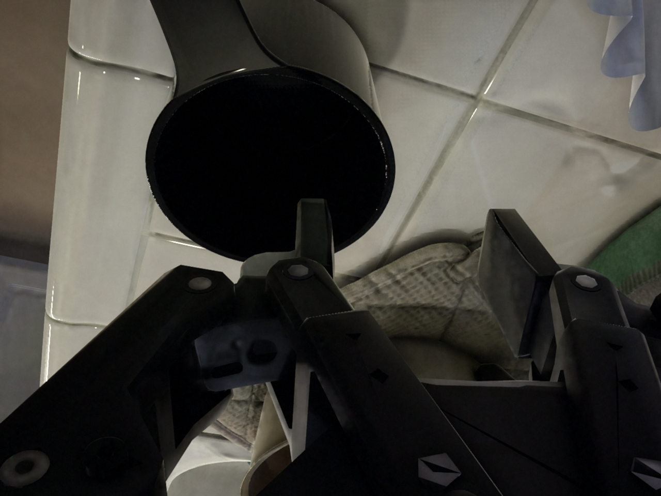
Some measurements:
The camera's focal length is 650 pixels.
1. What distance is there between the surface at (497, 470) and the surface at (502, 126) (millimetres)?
It's about 203 mm.
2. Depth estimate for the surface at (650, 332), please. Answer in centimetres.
12.3 cm or so.
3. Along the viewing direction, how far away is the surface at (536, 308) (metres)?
The camera is 0.138 m from the surface at (536, 308).
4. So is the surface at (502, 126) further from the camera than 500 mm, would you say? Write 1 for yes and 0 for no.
0
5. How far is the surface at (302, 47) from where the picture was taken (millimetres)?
The depth is 189 mm.
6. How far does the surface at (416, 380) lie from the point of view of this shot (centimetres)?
Maybe 8.8 cm.
